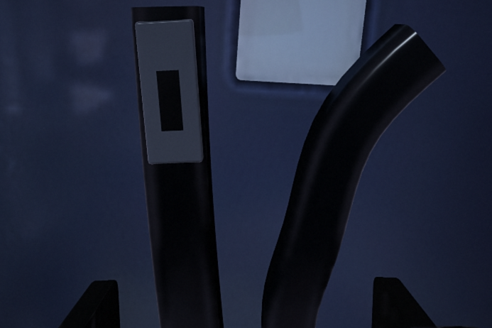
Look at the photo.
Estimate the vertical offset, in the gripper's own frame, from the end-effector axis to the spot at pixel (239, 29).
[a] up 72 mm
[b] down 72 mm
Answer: a
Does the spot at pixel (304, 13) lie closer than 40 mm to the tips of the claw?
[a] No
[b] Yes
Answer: a
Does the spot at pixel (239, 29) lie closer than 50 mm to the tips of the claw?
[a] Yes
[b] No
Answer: b
